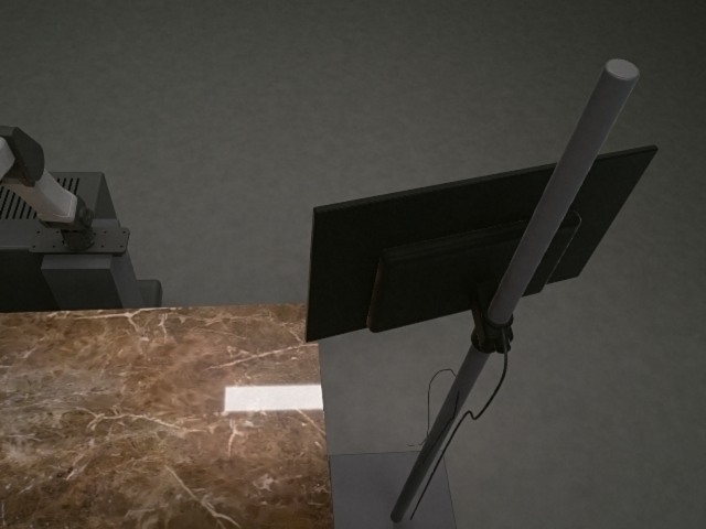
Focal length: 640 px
camera depth of the spot at pixel (566, 446) ... 200.4cm
which nearer the spot at pixel (94, 352) or the spot at pixel (9, 494) ... the spot at pixel (9, 494)
the spot at pixel (146, 474) observed depth ... 110.5cm
the spot at pixel (206, 403) depth ... 119.4cm
the spot at pixel (94, 352)–the spot at pixel (9, 494) distance ... 28.4cm
Distance (the spot at pixel (323, 452), the spot at pixel (566, 446)) ... 113.8cm
the spot at pixel (146, 474) to the spot at pixel (206, 403) straight line ... 16.0cm
estimated depth of the spot at pixel (323, 452) ... 115.9cm
